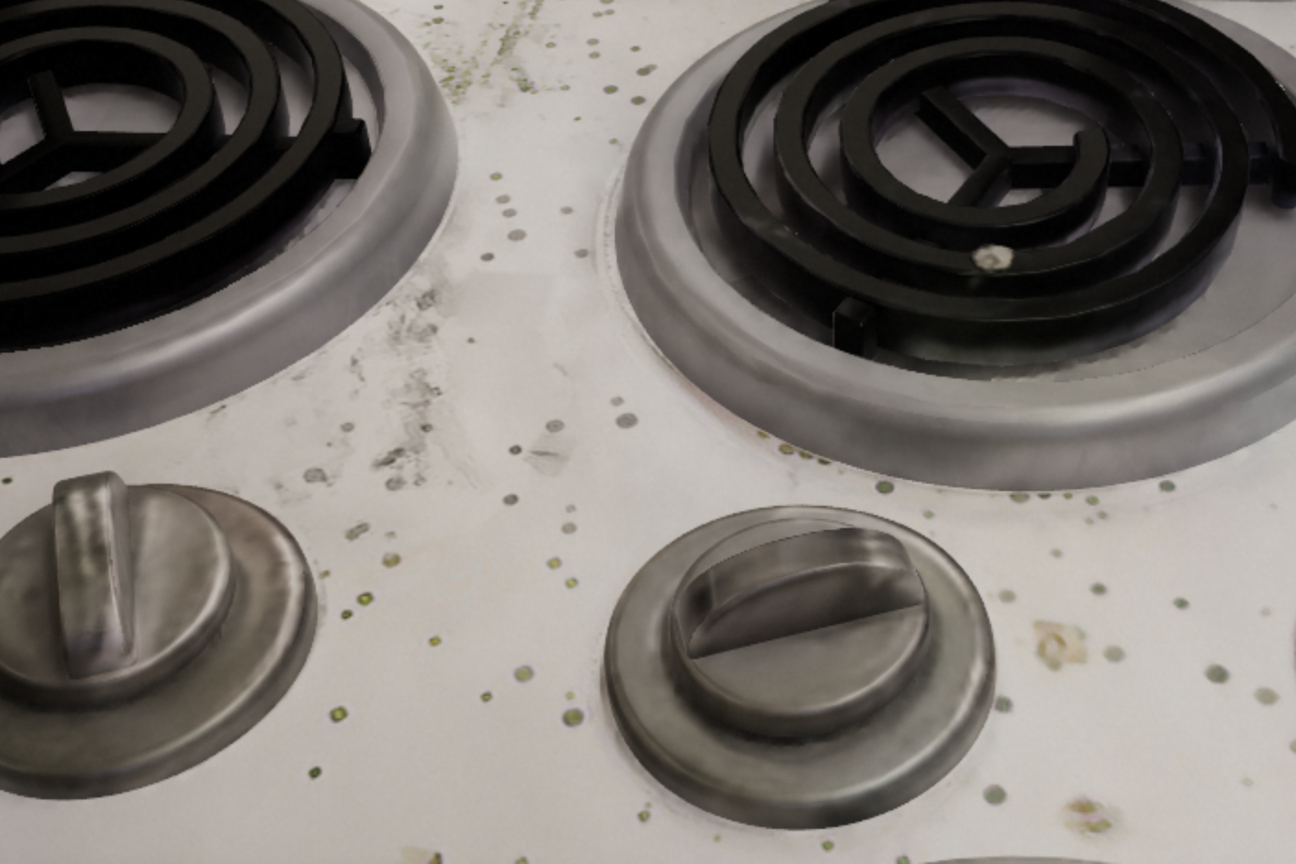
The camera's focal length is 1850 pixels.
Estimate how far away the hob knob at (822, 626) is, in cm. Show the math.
True size ≈ 3.5 cm
Endpoints: (668, 626), (930, 626)
Apparent size = 930 - 668 = 262 px
Distance from the camera = focal length · true size / apparent size = 1850 · 3.5 / 262 = 24.7 cm
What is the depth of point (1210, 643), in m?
0.256
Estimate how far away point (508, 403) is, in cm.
29.4
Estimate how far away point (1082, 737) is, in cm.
24.5
